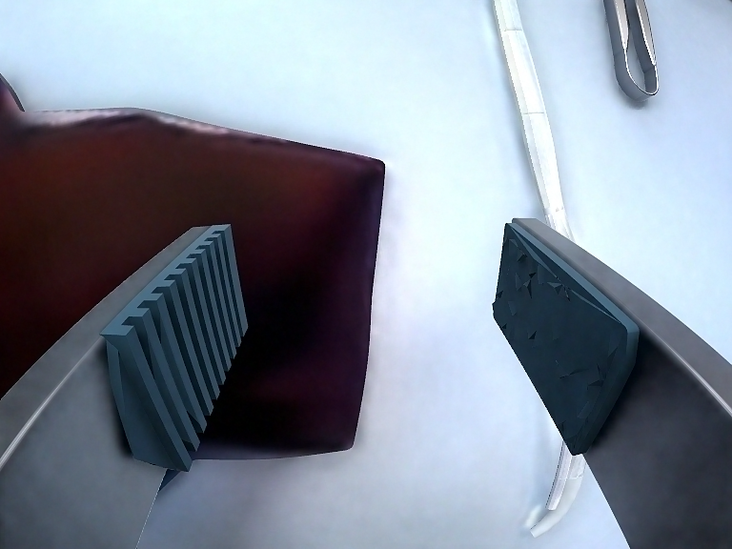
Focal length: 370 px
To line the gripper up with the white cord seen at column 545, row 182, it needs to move 6.4 centimetres right.
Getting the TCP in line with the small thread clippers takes 13.0 centimetres right and 5.9 centimetres up.
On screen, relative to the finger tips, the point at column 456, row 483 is lower.
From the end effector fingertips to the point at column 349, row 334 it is 4.5 centimetres.
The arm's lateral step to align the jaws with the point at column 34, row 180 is 12.9 centimetres left.
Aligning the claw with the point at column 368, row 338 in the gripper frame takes 0.1 centimetres right and 3.7 centimetres down.
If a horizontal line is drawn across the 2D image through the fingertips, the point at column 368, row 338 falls below it.
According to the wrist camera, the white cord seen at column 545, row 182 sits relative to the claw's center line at 1.2 centimetres up.
